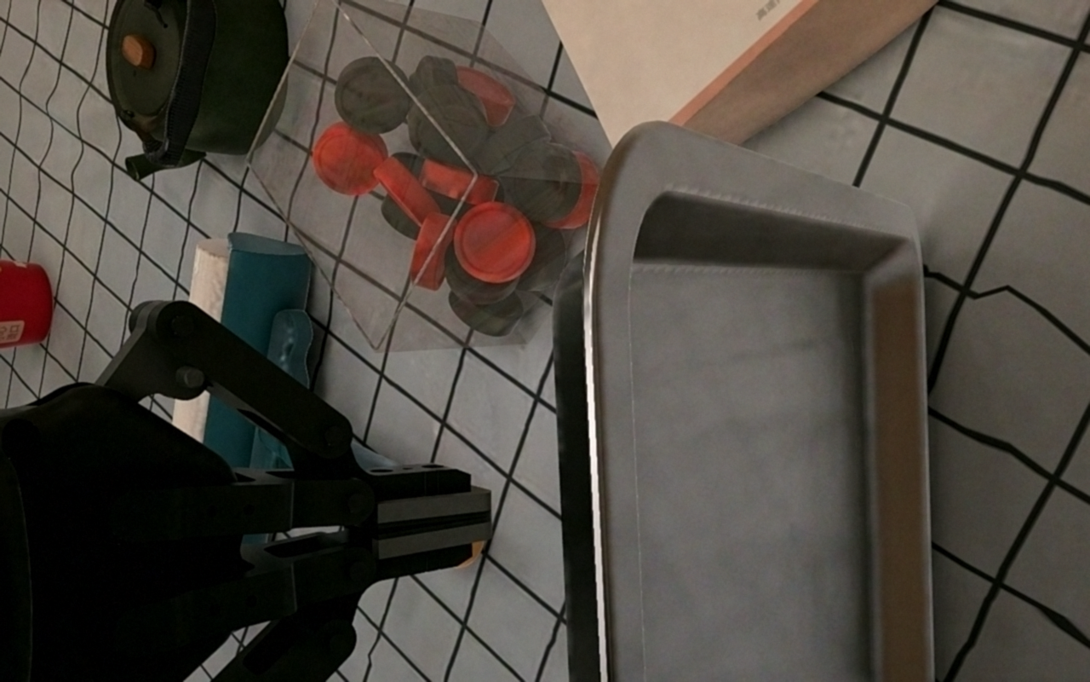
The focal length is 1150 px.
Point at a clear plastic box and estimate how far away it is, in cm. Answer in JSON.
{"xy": [421, 180], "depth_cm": 39.2}
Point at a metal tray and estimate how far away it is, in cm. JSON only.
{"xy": [708, 402], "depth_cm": 20.9}
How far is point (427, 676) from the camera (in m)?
0.52
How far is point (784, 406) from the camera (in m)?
0.26
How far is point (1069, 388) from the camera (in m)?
0.33
